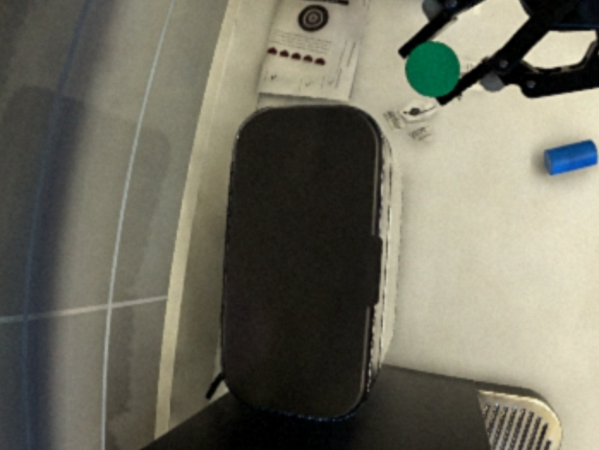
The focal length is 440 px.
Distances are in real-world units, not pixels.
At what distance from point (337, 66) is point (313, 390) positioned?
0.395 meters

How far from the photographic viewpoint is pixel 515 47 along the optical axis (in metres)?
0.198

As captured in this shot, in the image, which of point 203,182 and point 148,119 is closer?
point 148,119

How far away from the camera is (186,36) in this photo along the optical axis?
42.2 centimetres

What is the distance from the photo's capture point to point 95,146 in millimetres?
340

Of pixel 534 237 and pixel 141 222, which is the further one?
pixel 534 237

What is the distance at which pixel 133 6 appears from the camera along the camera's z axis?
1.104 feet

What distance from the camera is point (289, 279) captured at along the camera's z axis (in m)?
0.326

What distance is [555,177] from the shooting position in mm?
461

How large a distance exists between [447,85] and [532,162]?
0.320 metres

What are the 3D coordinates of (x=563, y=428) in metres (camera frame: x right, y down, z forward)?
(0.321, 0.265, 0.446)

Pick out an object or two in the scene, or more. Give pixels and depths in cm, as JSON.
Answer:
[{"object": "printed paper sheet", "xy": [306, 35], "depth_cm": 54.9}, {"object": "green cylinder", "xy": [424, 59], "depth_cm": 21.7}, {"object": "silver bin", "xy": [292, 280], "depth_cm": 32.5}]

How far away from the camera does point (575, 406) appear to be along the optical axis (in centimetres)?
44.3

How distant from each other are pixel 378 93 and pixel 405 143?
2.87 inches

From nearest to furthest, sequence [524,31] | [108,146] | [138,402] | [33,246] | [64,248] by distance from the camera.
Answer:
1. [524,31]
2. [33,246]
3. [64,248]
4. [108,146]
5. [138,402]

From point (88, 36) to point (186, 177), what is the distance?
20.8 centimetres

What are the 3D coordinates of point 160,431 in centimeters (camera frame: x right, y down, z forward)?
(-17.3, 25.6, 49.0)

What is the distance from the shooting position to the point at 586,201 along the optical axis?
0.448 metres
